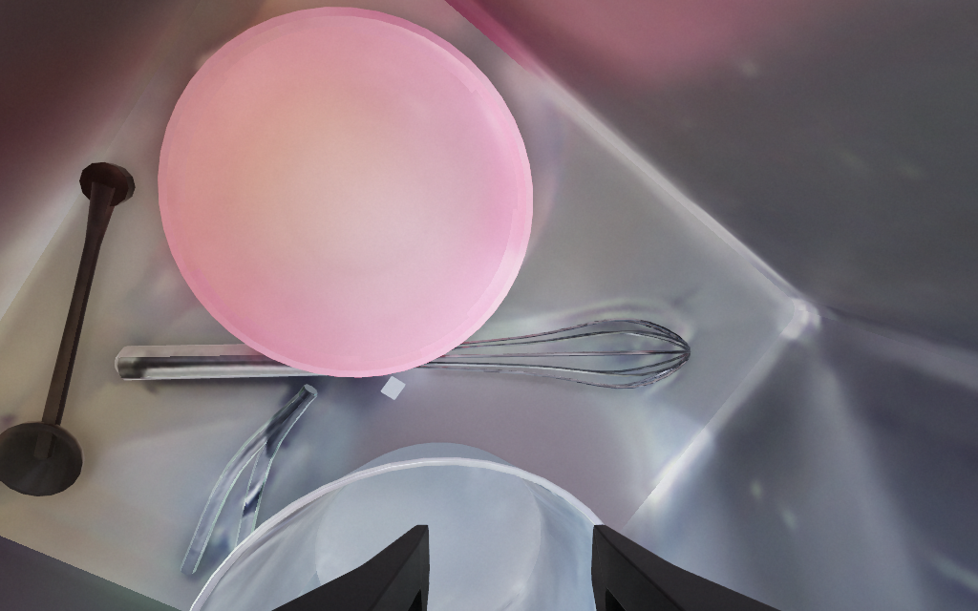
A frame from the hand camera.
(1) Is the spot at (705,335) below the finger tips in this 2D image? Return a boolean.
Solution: False.
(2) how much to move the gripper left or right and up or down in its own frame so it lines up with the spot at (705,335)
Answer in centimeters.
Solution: To center the spot at (705,335) on the tool axis, the gripper moves 15.0 centimeters to the right and 2.1 centimeters down.
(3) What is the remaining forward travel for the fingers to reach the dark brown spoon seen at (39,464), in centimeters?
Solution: That'd be 19.8 centimeters.
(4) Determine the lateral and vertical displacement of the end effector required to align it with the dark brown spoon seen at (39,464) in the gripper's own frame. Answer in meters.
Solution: Shift 0.277 meters to the left and 0.081 meters down.
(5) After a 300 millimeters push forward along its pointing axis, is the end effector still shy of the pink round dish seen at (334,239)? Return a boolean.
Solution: false
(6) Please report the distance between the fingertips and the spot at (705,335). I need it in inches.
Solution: Distance is 12.3 inches.
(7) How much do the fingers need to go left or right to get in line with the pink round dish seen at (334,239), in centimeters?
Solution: I'd say 9.8 centimeters to the left.
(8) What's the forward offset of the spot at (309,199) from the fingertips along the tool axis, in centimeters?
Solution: I'd say 22.0 centimeters.
